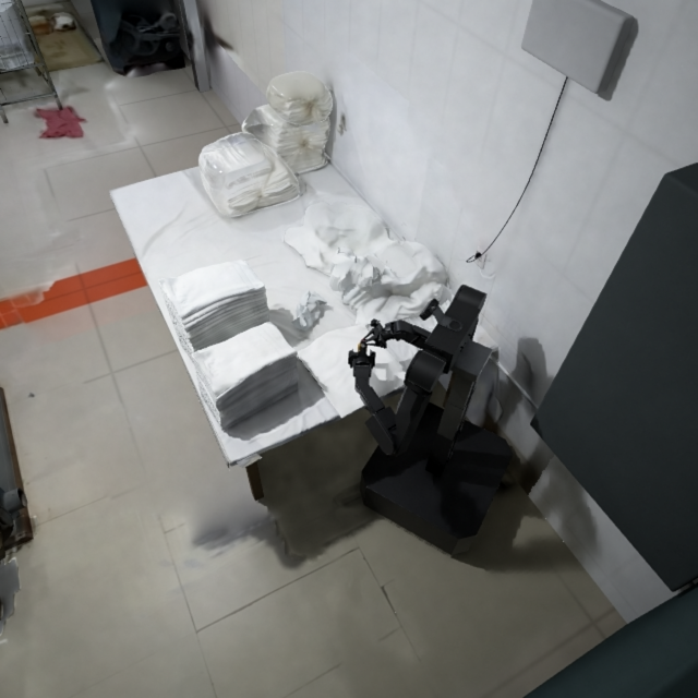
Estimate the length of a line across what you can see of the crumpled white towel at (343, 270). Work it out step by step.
Physical size ≈ 22.0 cm
Edge pixels: (330, 263), (369, 285)
Apparent size = sqrt((369 - 330)^2 + (285 - 263)^2) = 45 px
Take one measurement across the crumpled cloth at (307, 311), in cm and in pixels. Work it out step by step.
Physical size ≈ 19.3 cm
Edge pixels: (298, 328), (317, 293)
Apparent size = sqrt((317 - 298)^2 + (328 - 293)^2) = 40 px
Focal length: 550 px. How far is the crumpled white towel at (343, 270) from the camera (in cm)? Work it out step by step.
Distance = focal length * physical size / apparent size = 550 * 22.0 / 45 = 268.9 cm
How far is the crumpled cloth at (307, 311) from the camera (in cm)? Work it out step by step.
Distance = focal length * physical size / apparent size = 550 * 19.3 / 40 = 265.4 cm
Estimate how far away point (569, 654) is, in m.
2.436
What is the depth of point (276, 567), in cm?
263.2
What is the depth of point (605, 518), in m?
2.396
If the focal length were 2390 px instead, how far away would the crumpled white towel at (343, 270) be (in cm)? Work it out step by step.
Distance = focal length * physical size / apparent size = 2390 * 22.0 / 45 = 1168.4 cm
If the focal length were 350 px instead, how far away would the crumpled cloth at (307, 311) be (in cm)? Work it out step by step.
Distance = focal length * physical size / apparent size = 350 * 19.3 / 40 = 168.9 cm
